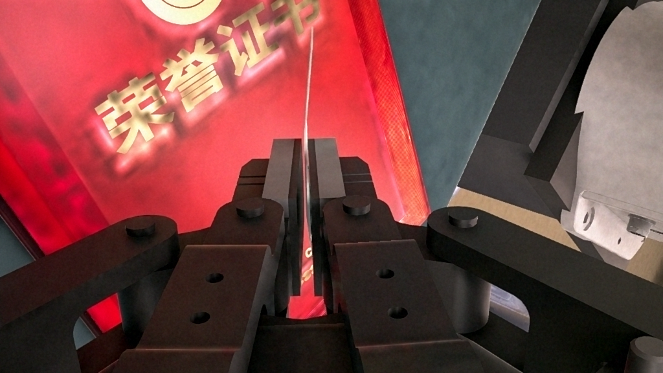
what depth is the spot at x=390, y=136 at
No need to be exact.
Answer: 11 in
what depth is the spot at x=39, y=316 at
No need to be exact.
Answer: 4 in
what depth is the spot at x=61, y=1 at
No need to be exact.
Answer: 7 in
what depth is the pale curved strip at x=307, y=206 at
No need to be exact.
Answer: 6 in
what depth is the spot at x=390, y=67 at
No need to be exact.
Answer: 11 in
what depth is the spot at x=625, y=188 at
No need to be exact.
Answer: 16 in
